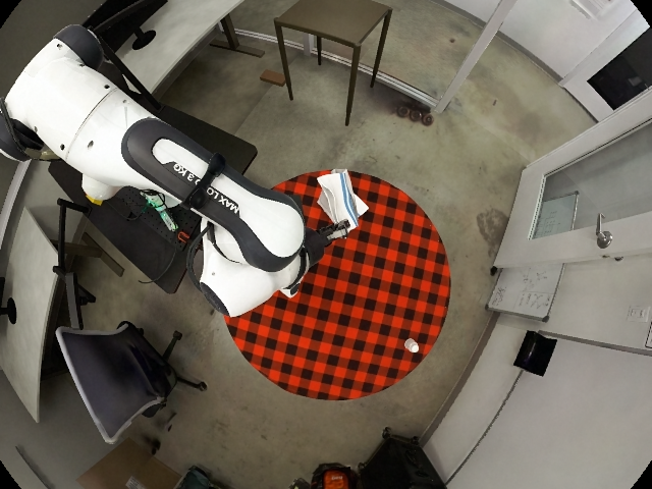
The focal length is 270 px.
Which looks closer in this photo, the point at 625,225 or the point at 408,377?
the point at 625,225

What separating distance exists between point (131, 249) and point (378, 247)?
949mm

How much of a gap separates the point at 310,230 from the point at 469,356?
70.54 inches

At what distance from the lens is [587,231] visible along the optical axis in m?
0.90

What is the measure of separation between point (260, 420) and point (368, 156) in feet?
6.71

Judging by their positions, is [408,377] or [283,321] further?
[408,377]

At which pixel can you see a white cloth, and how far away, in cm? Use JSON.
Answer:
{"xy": [331, 203], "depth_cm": 59.5}

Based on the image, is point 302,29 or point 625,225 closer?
point 625,225

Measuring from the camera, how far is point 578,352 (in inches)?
31.16

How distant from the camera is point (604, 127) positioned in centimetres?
86.7

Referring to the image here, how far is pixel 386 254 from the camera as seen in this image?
100.3cm

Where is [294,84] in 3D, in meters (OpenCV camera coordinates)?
(-0.252, -1.301, 1.909)

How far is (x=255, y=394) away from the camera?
1.63 meters

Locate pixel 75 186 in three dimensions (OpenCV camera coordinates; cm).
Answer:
(-119.4, -27.5, 87.1)

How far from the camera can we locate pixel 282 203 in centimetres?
31.8

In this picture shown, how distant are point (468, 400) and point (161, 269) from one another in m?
1.89

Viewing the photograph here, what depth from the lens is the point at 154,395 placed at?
106.0cm

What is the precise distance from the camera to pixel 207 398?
161.4 cm
